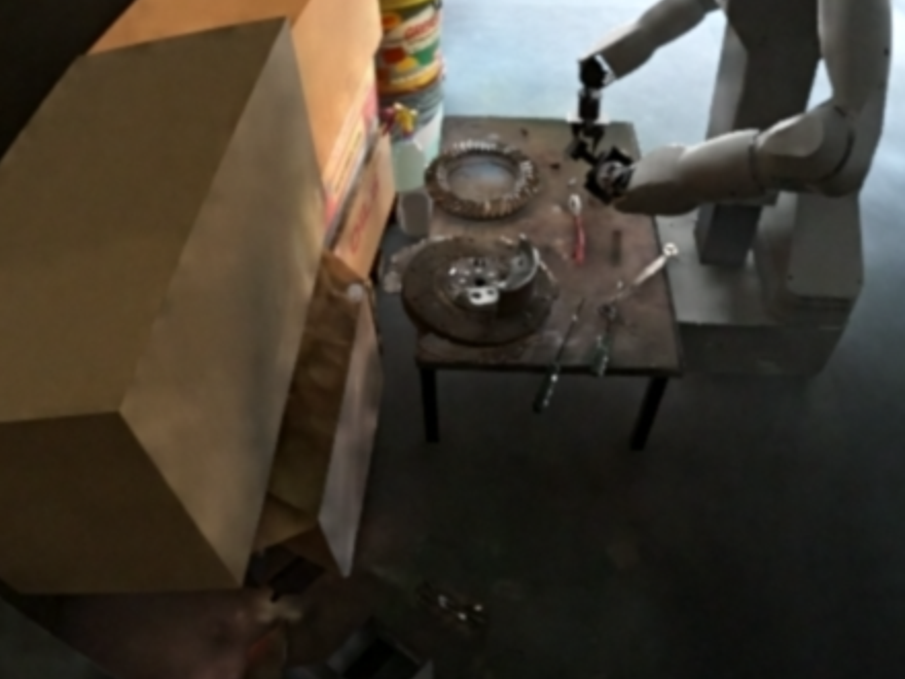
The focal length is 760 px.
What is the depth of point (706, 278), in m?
1.674
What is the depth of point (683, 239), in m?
1.764
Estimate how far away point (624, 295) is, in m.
1.521
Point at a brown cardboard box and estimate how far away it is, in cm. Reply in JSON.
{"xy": [323, 400], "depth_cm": 118.6}
